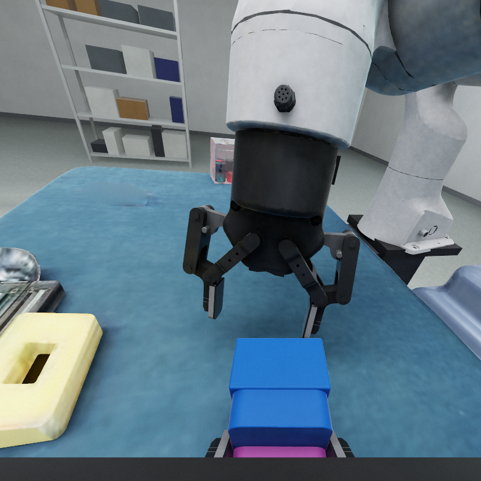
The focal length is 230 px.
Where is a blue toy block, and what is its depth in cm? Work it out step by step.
Location: (292, 371)
Edges: (230, 393), (329, 393)
Span in the image = 329 - 230 = 99 px
True span ≈ 6.1 cm
Depth = focal length * true span / span in the image = 230 * 6.1 / 99 = 14.2 cm
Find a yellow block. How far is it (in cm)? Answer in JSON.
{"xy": [29, 401], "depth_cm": 18.2}
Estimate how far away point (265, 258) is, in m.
0.194
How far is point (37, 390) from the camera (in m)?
0.189
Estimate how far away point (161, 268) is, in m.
0.375
